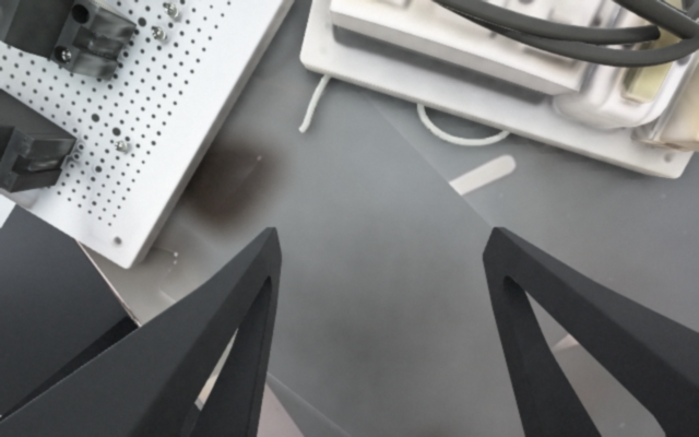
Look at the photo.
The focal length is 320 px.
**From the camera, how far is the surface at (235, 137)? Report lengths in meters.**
0.177 m.

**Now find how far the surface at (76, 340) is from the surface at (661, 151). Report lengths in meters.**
0.778 m.

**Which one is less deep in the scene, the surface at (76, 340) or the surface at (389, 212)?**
The surface at (389, 212).

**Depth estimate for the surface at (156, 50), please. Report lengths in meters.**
0.154 m.

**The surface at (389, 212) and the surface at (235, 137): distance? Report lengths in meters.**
0.096 m.

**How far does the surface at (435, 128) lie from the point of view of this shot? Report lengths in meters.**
0.171 m.

